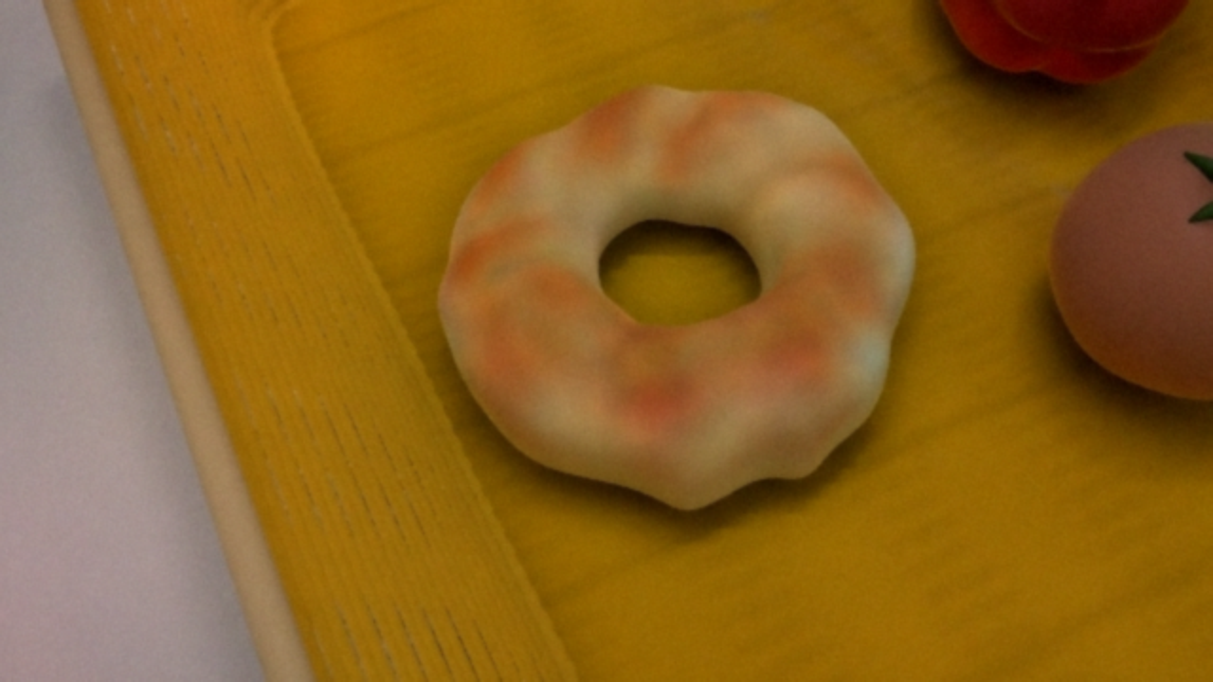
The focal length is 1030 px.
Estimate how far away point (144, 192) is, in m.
0.20
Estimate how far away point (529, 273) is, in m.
0.22
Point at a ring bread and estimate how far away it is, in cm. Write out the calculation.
Pixel: (827, 277)
Opposite edges: (455, 227), (890, 346)
Span in pixels = √((890 - 455)² + (346 - 227)²) = 451 px
Actual span ≈ 9.9 cm
Depth = focal length × actual span / span in pixels = 1030 × 9.9 / 451 = 22.6 cm
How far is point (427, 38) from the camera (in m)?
0.29
